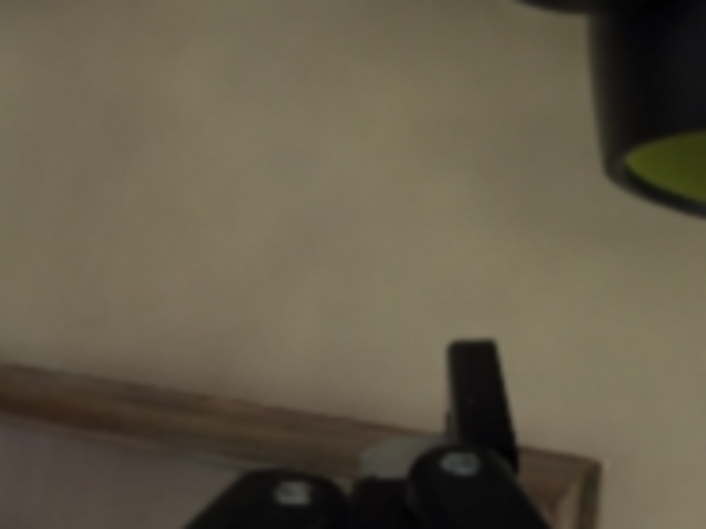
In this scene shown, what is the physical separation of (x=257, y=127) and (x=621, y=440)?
0.824 ft

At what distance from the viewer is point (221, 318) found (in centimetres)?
58.4

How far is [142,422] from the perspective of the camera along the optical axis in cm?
57.5

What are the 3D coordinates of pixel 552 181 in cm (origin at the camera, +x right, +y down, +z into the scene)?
(9.7, -4.0, 52.7)

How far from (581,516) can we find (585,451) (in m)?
0.034

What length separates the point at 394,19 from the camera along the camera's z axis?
0.573 m

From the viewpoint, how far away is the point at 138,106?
2.052ft

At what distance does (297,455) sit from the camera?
21.24 inches

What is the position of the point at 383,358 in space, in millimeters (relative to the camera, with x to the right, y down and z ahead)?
(16, 46, 546)

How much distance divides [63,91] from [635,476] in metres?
0.388

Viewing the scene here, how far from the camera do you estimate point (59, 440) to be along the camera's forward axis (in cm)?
60.4

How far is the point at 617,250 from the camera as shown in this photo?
51.0cm

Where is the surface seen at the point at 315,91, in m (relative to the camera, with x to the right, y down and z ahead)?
(-0.020, -0.093, 0.584)

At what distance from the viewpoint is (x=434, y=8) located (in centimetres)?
56.5

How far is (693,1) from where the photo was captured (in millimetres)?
156
